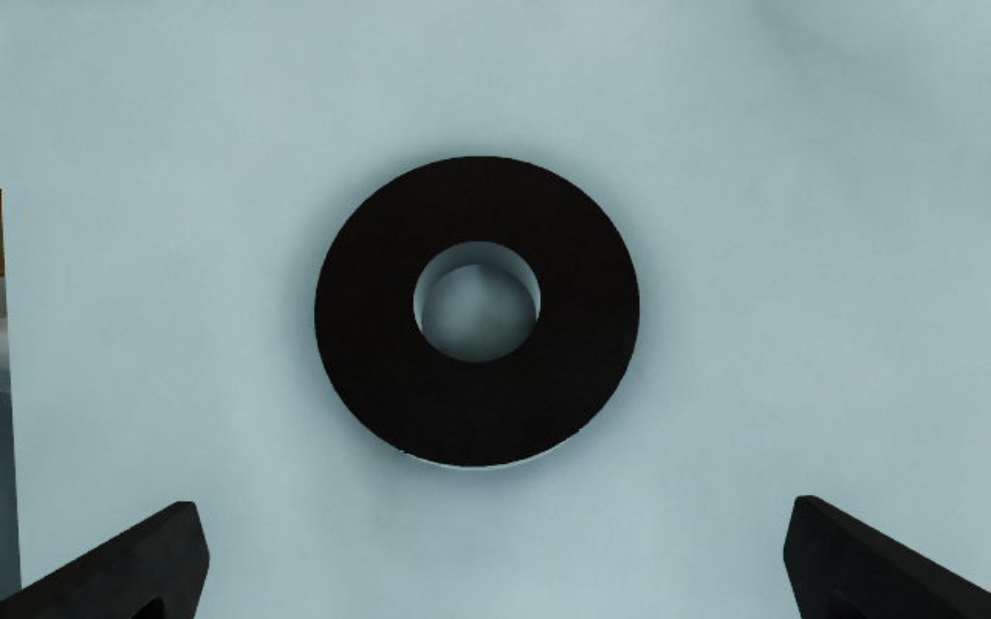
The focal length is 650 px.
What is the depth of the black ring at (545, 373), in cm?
16.4
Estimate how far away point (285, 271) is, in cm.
18.1
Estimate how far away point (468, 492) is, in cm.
16.4
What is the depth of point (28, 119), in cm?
19.6
